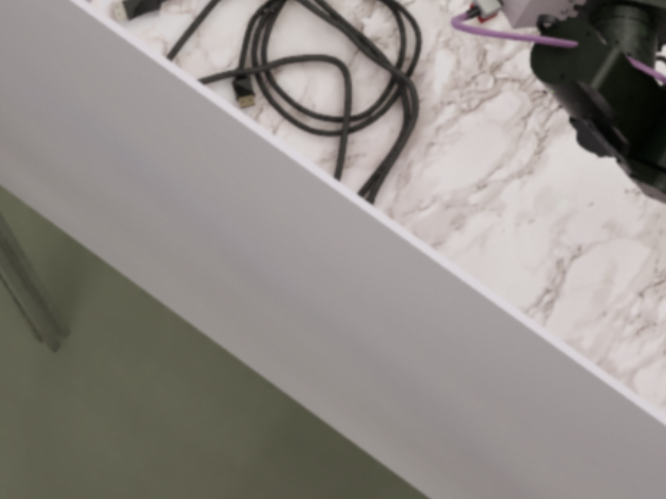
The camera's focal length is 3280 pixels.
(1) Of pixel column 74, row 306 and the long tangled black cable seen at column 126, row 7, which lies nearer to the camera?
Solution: the long tangled black cable seen at column 126, row 7
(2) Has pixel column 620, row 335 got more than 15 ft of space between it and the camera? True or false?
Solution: false
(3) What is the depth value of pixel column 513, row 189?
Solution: I'd say 9.4 ft.
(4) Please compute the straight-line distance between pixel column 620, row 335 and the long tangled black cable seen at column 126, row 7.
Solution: That's roughly 1.7 ft.
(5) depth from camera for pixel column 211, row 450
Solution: I'd estimate 11.8 ft.
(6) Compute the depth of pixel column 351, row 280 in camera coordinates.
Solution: Roughly 7.1 ft.
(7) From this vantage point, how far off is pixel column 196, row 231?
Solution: The depth is 7.9 ft.
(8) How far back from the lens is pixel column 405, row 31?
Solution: Approximately 9.5 ft.
